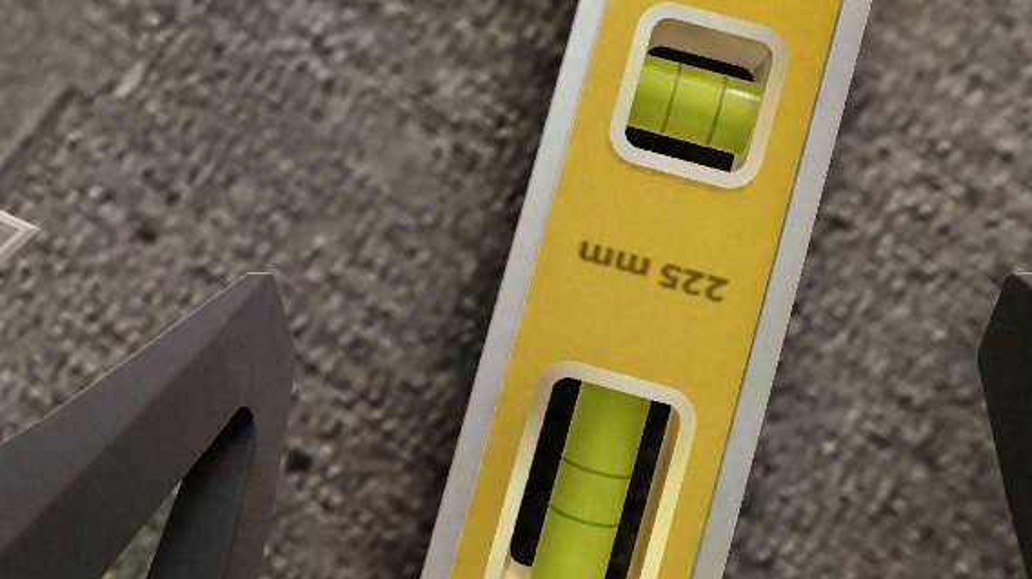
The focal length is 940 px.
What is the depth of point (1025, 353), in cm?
10.0
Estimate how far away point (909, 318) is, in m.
0.144
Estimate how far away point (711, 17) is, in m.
0.130
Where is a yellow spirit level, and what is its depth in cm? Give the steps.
Position in the image: (622, 244)
Opposite edges: (525, 197), (801, 269)
Size in the image = √((801 - 525)² + (269 - 197)²) = 285 px
Actual size ≈ 3.8 cm
Depth = focal length × actual size / size in the image = 940 × 3.8 / 285 = 12.5 cm
